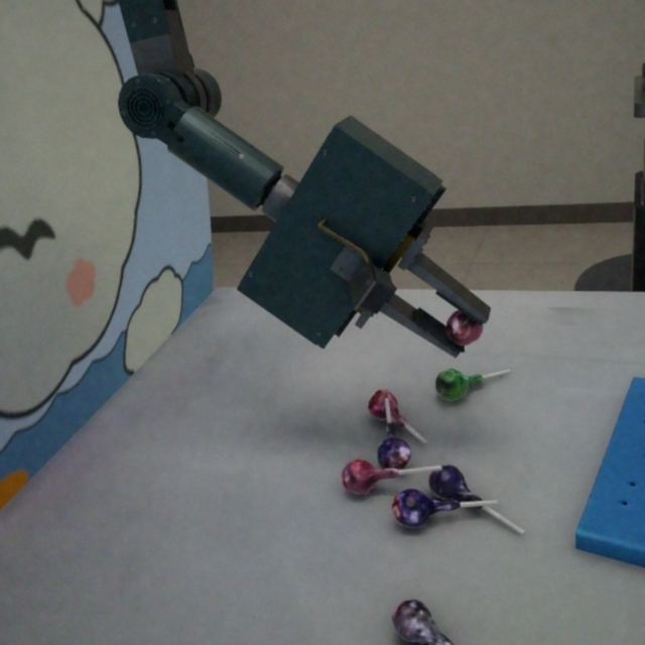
For this photo, is the point at (x=286, y=346) or the purple lollipop @ (x=411, y=503) closer to the camera? The purple lollipop @ (x=411, y=503) is the nearer one.
Estimate how far from the lens the pink lollipop @ (x=457, y=324) is. Looks like 52.8 cm.
How far away from the viewer does the green lollipop @ (x=447, y=389) sit? 64.1 cm, roughly.
Range to the point at (x=440, y=368)? Looks like 70.8 cm.
Camera-wise, the point at (x=466, y=454) or the point at (x=197, y=382), which is closer? The point at (x=466, y=454), by the look of it.
